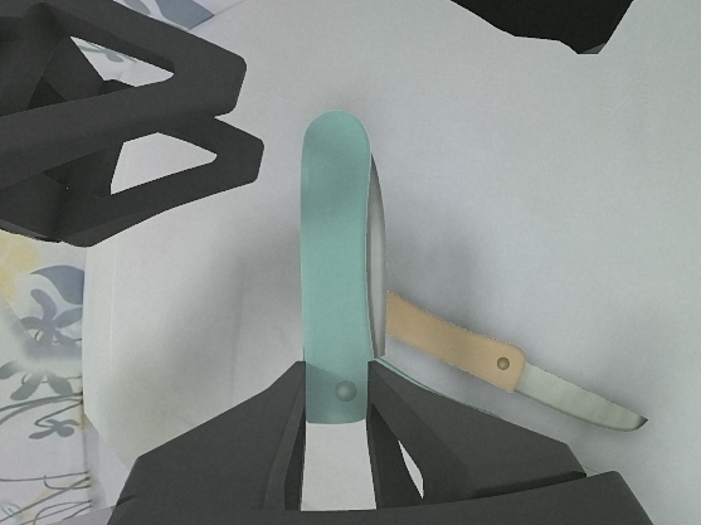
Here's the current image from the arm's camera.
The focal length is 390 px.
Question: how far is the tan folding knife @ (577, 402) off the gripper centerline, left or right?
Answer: 12.2 centimeters to the right

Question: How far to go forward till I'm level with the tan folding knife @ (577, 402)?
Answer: 2.1 centimeters

